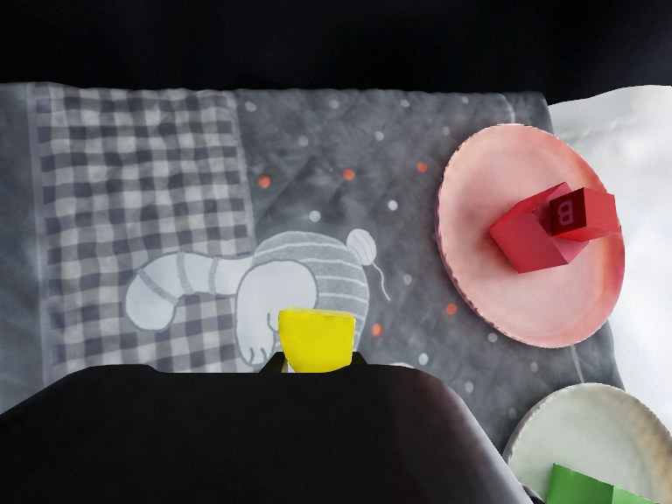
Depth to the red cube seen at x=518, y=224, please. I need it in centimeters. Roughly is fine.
30 centimeters
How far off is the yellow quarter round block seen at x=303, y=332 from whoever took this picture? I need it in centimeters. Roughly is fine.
13 centimeters
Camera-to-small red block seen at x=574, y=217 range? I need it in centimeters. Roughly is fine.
27 centimeters
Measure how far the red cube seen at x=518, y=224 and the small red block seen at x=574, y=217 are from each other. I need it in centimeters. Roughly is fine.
4 centimeters
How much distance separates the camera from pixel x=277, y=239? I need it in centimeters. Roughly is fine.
28 centimeters
